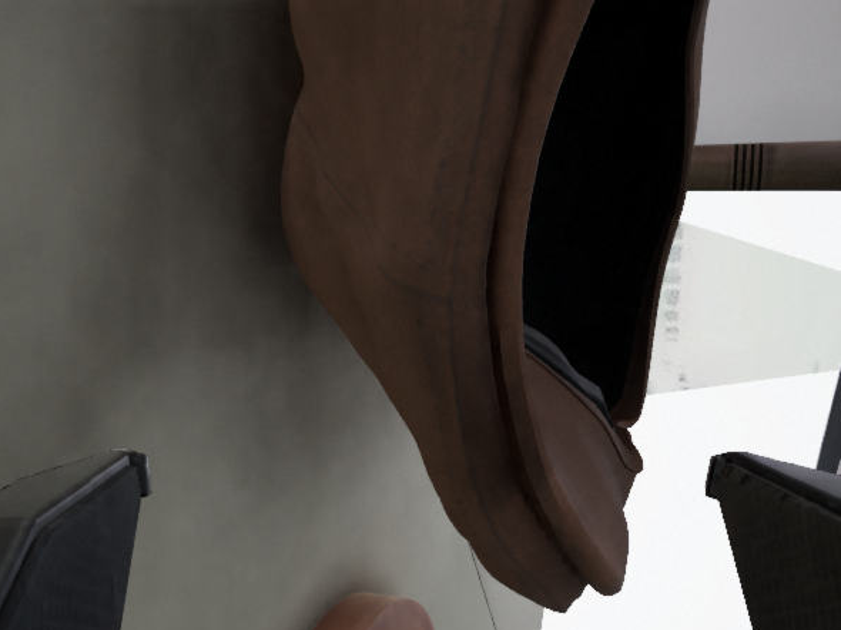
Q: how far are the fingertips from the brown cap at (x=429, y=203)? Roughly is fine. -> 1 inch
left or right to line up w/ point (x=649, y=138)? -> right
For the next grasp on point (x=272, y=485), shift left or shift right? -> left
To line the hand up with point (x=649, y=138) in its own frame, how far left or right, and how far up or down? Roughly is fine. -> right by 3 inches, then down by 1 inch
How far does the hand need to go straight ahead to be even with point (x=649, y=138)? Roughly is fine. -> 9 inches
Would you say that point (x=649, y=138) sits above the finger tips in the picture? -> yes
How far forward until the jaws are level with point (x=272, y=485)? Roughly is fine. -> 4 inches
